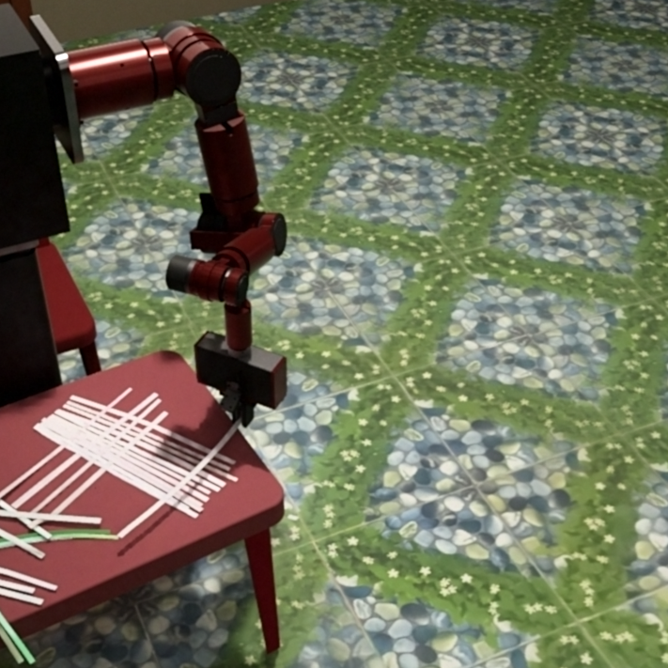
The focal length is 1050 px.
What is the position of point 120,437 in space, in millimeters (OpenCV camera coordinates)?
(-366, 177, 1784)

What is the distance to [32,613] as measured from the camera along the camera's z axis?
1.512m

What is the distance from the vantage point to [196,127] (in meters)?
1.730

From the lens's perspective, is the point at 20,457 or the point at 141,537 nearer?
the point at 141,537

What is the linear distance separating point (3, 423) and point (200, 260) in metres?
0.493

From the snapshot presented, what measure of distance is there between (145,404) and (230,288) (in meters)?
0.372

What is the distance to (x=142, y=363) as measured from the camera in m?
1.934

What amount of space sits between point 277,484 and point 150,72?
27.16 inches

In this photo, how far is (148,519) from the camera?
1.649 metres

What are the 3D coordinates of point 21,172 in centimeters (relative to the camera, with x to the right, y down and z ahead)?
(-48.4, -25.0, 162.0)

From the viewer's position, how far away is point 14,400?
74.15 inches

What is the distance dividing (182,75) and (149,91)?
0.062m

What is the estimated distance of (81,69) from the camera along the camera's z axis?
1.629 m

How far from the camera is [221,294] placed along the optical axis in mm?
1608

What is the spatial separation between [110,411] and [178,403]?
4.68 inches

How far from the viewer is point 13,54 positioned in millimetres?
1508

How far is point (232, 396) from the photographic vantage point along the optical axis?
5.634 feet

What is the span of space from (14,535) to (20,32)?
2.508 feet

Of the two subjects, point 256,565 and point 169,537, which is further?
point 256,565

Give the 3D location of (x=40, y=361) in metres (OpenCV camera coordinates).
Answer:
(-0.523, 0.049, 1.859)

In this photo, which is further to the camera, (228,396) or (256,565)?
(256,565)

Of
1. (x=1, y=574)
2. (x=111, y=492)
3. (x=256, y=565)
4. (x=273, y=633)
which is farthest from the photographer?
(x=273, y=633)

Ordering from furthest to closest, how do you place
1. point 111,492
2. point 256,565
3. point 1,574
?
point 256,565 > point 111,492 > point 1,574
